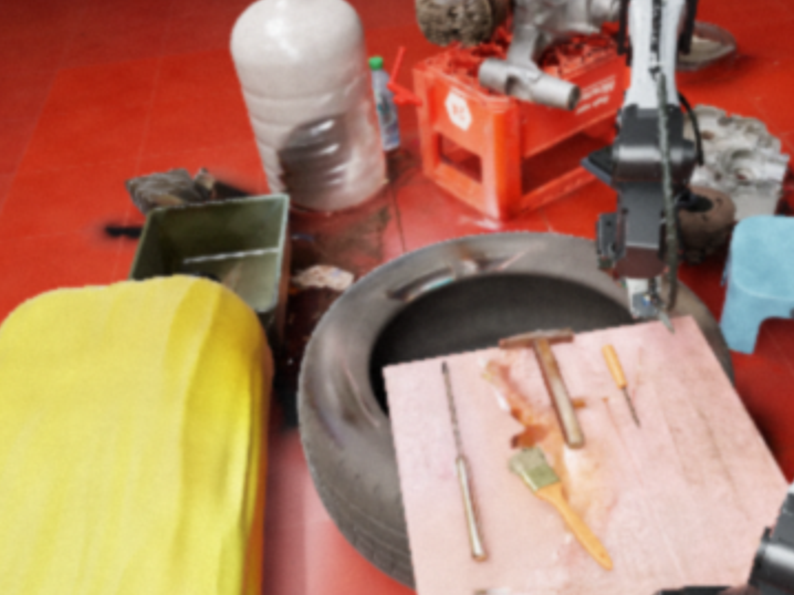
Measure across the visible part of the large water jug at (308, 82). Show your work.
Actual size ≈ 25.6 cm
Endpoints: (244, 99), (369, 68)
Apparent size = √((369 − 244)² + (99 − 68)²) = 129 px
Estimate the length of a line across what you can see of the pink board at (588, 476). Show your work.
Actual size ≈ 43.9 cm
Endpoints: (404, 509), (767, 446)
Apparent size = √((767 − 404)² + (509 − 446)²) = 368 px
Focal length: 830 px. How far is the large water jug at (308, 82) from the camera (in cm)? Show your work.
Distance = focal length × actual size / apparent size = 830 × 25.6 / 129 = 164.7 cm
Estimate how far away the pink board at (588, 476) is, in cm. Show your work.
Distance = focal length × actual size / apparent size = 830 × 43.9 / 368 = 99.0 cm
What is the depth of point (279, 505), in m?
1.276
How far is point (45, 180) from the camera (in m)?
2.006
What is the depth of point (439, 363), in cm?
114.4
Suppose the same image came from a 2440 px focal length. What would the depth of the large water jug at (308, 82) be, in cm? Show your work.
Distance = focal length × actual size / apparent size = 2440 × 25.6 / 129 = 484.2 cm
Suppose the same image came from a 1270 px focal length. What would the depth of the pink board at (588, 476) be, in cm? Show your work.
Distance = focal length × actual size / apparent size = 1270 × 43.9 / 368 = 151.5 cm
